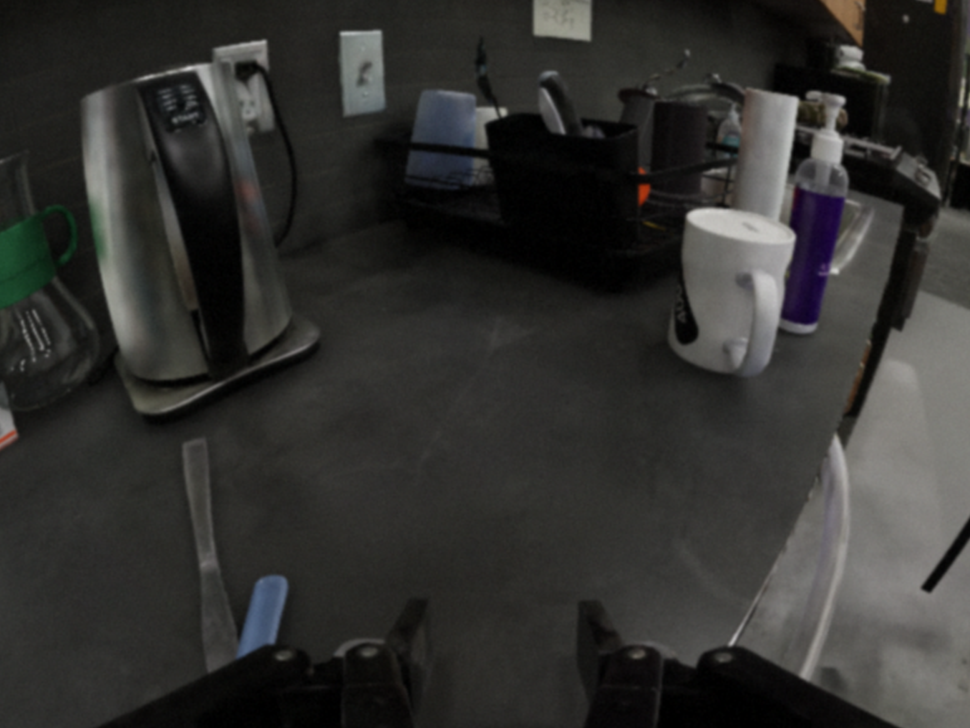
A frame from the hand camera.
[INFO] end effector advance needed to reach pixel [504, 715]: 0.033 m.
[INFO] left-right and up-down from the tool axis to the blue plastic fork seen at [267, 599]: Left 0.112 m, down 0.026 m.
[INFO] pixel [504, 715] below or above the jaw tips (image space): Below.
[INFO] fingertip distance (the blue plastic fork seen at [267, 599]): 0.135 m.
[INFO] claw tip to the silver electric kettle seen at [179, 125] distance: 0.290 m.
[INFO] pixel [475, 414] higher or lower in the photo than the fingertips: Higher.
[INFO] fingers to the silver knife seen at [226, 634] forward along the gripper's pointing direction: 0.053 m.
